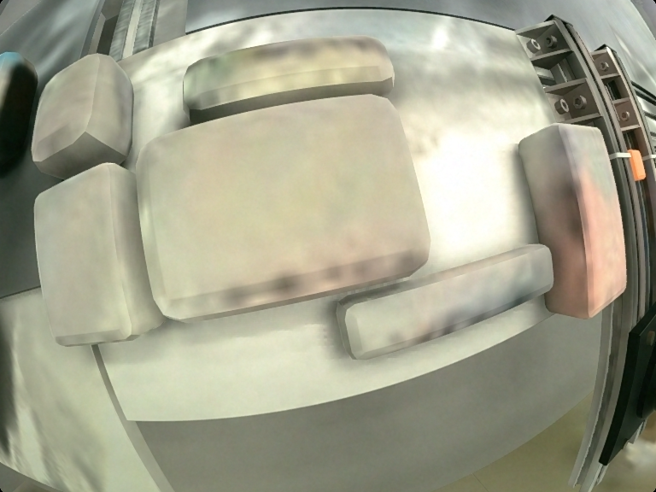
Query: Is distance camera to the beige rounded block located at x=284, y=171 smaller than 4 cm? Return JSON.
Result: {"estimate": false}
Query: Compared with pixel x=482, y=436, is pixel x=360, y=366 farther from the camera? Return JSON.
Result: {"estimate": false}
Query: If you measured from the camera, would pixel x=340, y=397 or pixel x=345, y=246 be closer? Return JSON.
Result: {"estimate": "pixel x=345, y=246"}
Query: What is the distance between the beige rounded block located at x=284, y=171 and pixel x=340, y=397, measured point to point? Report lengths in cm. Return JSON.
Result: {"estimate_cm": 9.3}
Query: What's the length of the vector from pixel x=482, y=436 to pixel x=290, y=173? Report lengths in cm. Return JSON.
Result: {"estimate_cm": 140.2}
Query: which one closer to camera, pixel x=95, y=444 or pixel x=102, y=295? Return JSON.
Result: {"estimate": "pixel x=102, y=295"}
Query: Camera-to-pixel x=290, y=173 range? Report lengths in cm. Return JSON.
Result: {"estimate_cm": 7.8}
